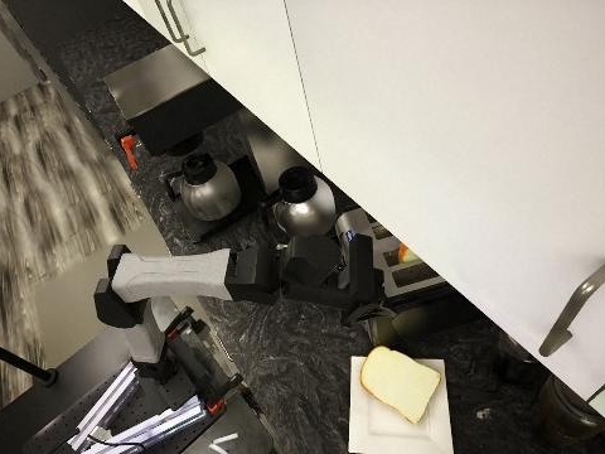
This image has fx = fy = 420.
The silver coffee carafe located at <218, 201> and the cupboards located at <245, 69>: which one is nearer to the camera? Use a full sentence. For the silver coffee carafe located at <218, 201> versus the cupboards located at <245, 69>, closer to the camera is the cupboards.
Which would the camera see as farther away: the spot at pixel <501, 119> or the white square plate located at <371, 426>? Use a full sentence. Looking at the spot at pixel <501, 119> and the white square plate located at <371, 426>, the one further back is the white square plate located at <371, 426>.
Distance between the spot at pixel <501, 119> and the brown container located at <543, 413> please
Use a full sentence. The spot at pixel <501, 119> and the brown container located at <543, 413> are 0.585m apart.
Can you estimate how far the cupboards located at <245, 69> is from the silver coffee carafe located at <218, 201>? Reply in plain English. Straight-line distance, the silver coffee carafe located at <218, 201> to the cupboards located at <245, 69>: 0.557m.
